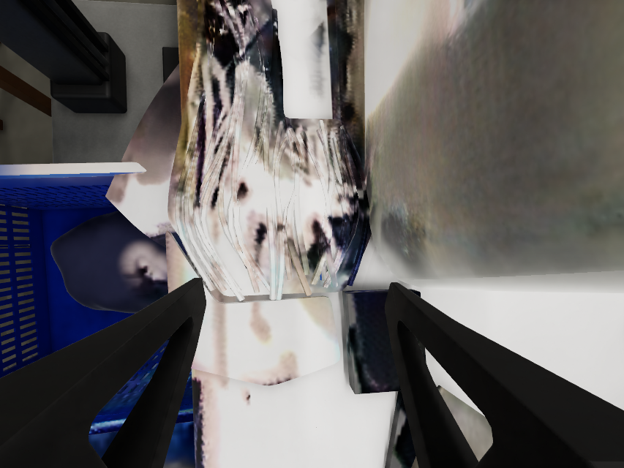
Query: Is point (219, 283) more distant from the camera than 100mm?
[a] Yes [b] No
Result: a
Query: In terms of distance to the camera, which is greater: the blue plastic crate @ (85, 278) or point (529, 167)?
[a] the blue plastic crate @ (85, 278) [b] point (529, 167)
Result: a
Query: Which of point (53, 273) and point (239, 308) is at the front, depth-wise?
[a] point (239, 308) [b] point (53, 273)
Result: a
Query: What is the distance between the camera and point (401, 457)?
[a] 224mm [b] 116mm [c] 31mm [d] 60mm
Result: a
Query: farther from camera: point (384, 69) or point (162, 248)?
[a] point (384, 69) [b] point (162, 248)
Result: b
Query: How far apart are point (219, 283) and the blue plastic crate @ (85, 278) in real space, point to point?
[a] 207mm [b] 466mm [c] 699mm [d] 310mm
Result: c
